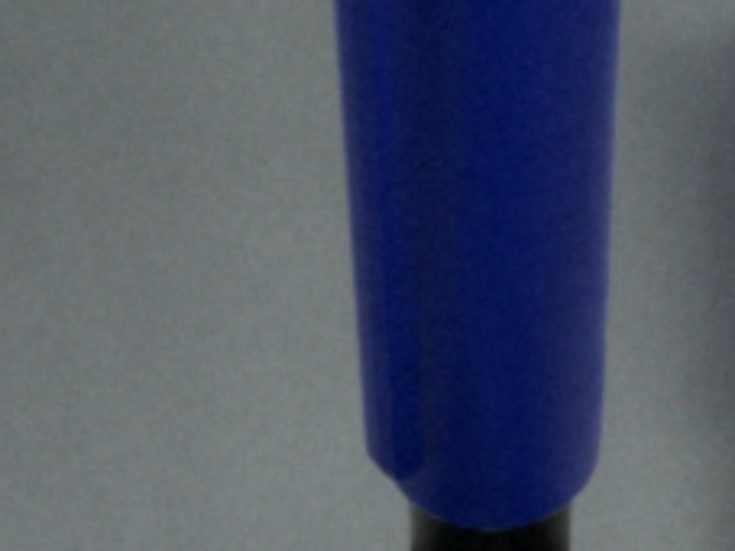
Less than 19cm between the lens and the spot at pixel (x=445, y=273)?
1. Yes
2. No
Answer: 1. Yes
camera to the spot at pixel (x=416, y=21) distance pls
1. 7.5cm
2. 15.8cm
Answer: 1. 7.5cm
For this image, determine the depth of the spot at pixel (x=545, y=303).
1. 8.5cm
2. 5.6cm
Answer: 1. 8.5cm
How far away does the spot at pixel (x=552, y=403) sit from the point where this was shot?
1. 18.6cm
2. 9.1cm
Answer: 2. 9.1cm
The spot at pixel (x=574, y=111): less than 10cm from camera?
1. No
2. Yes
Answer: 2. Yes
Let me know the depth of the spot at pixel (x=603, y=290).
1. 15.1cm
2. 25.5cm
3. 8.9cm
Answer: 3. 8.9cm
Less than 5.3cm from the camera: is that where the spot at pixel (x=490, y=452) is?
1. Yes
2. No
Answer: 2. No
